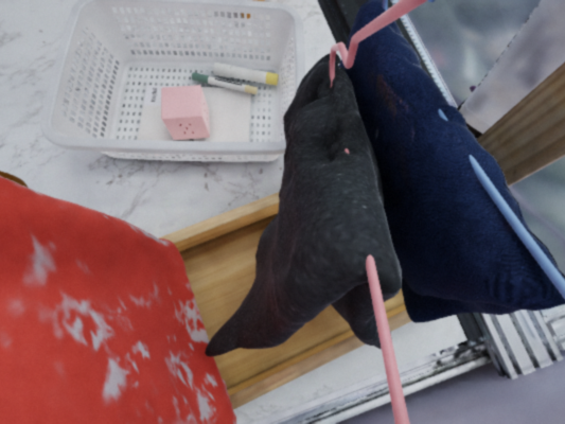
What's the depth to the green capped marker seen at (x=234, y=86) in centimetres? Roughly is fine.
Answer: 55
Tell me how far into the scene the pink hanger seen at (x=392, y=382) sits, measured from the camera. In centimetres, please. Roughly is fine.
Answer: 10
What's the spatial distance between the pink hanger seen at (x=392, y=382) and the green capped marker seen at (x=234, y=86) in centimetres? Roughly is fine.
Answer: 55
